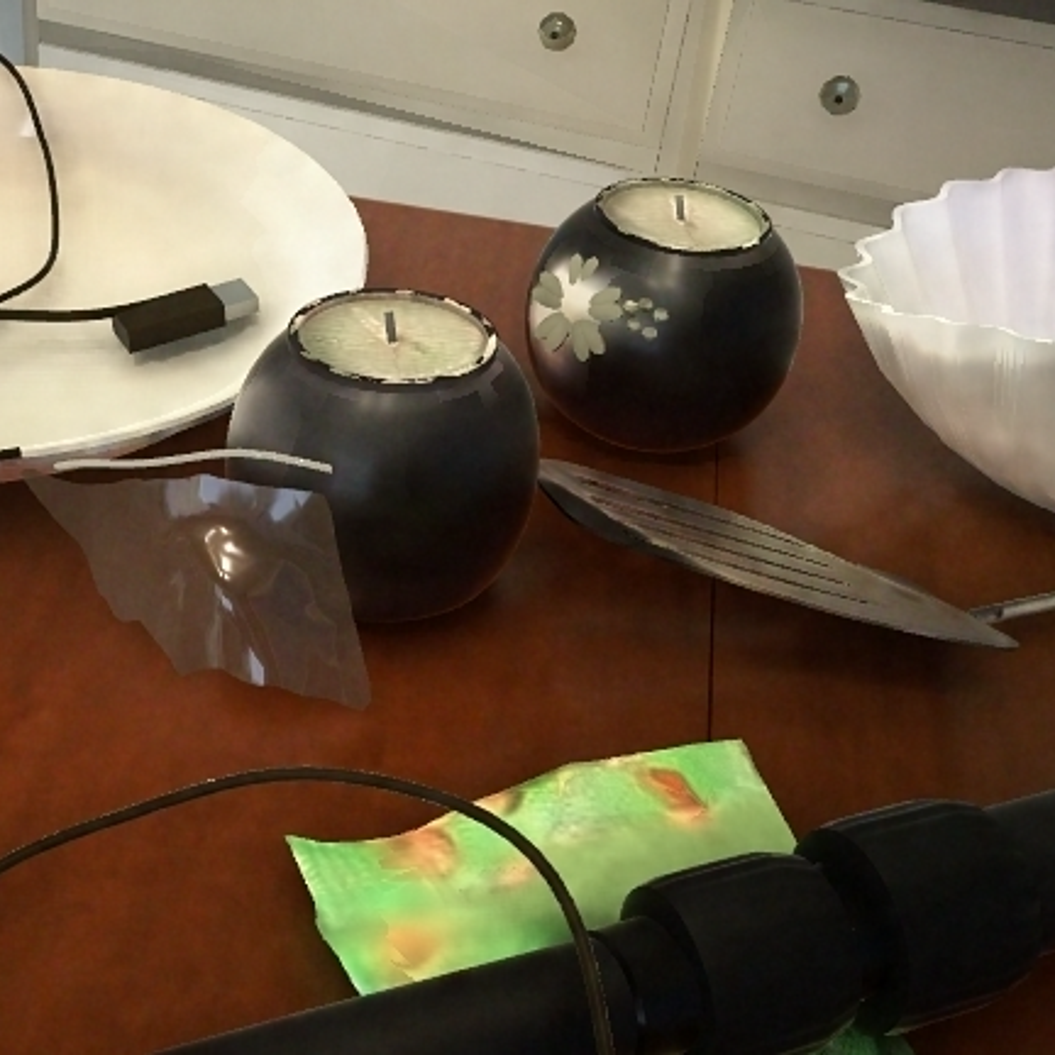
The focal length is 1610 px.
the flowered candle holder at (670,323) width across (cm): 6.6
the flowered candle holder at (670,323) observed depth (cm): 37.6
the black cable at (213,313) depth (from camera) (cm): 41.9
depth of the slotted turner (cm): 33.6
